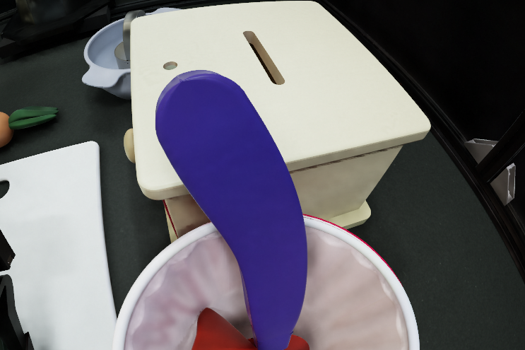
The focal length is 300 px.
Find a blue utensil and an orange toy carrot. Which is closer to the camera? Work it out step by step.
Blue utensil: at (249, 213), depth ≈ 8.5 cm
Orange toy carrot: at (0, 133), depth ≈ 23.3 cm
Depths: 8.5 < 23.3
Closer: blue utensil
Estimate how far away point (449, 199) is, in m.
0.24
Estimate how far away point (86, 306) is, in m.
0.17
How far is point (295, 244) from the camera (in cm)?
9.6
